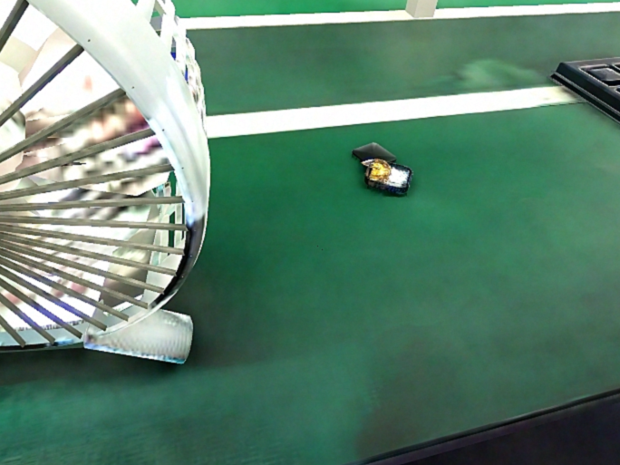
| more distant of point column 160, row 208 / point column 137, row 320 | point column 160, row 208 |
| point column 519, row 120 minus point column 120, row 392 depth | 27.1 centimetres |
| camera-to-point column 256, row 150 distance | 44.8 centimetres |
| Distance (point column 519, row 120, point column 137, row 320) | 50.8 centimetres |
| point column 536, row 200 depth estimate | 41.7 centimetres |
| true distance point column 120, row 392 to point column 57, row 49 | 20.1 centimetres |
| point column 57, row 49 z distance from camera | 20.0 centimetres |
